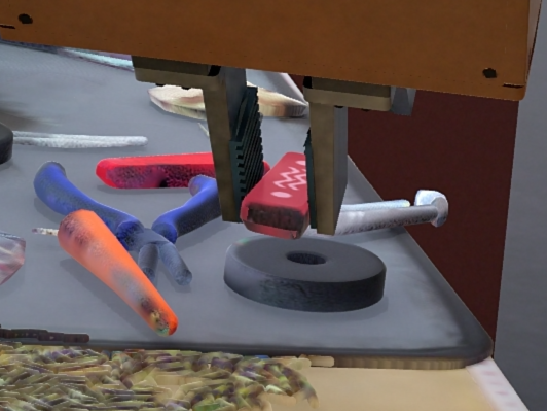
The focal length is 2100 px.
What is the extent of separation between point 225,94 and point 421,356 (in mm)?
167

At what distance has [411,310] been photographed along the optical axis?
2.676 feet

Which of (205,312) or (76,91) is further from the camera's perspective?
(76,91)

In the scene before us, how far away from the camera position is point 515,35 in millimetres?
580

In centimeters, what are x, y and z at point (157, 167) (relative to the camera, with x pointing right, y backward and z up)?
(-5.1, -93.6, 1.7)

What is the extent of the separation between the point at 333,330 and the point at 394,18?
22.4 centimetres

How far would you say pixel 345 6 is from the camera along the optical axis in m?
0.586

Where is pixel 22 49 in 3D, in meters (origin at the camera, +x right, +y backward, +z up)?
(-0.144, -1.201, 0.089)

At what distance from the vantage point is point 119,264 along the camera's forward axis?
30.96 inches

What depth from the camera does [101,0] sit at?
60.5 centimetres

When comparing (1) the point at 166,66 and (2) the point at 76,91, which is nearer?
(1) the point at 166,66

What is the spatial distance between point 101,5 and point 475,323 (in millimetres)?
257

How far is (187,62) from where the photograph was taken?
622mm

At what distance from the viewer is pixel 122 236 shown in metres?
0.844

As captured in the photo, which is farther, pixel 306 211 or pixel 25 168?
pixel 25 168

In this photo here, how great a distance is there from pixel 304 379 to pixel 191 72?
0.152 metres

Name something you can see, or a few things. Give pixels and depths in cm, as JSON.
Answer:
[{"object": "black foam disc", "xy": [329, 266], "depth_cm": 81.5}, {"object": "blue pliers", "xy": [134, 230], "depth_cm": 84.3}]

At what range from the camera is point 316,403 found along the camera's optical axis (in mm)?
714
